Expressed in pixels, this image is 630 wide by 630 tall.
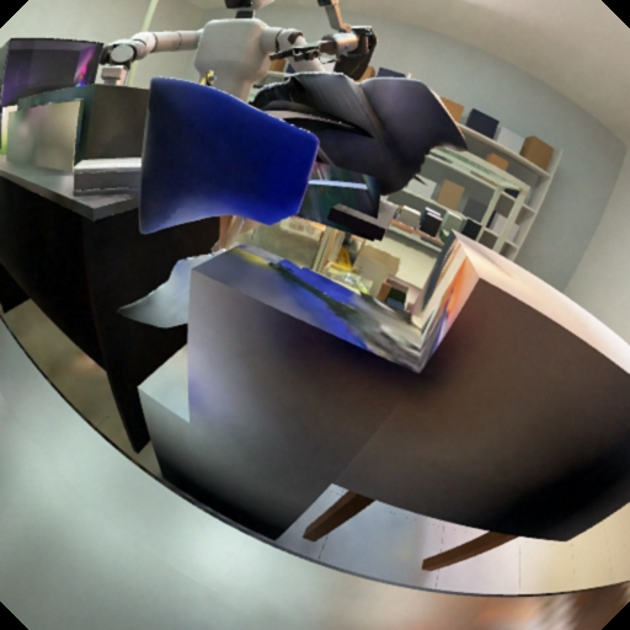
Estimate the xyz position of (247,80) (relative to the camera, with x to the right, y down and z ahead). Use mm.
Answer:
(-245, -855, 810)

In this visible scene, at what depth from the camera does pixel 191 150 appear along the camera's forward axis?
0.23m

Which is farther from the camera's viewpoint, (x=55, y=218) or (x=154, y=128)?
(x=55, y=218)

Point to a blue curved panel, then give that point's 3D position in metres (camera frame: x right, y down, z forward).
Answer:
(260, 161), at (-0.045, -0.125, 0.215)

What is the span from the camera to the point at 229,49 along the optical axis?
0.68m

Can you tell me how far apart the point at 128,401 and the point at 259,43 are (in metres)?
1.17

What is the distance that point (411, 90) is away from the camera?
0.931 feet

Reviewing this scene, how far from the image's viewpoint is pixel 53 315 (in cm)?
55.1

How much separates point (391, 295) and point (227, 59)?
147.8cm

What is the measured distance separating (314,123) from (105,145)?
0.46m

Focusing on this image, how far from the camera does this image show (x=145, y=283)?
51.9cm

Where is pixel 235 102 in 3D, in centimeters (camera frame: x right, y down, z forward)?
(-6.6, -17.7, 19.3)

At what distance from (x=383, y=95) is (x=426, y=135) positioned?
0.09 m

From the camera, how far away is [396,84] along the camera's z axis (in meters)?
0.29

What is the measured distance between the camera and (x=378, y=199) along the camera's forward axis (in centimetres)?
32.7

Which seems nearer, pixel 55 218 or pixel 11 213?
pixel 55 218

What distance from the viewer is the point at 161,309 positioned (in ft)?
1.18

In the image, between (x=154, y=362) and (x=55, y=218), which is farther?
(x=154, y=362)
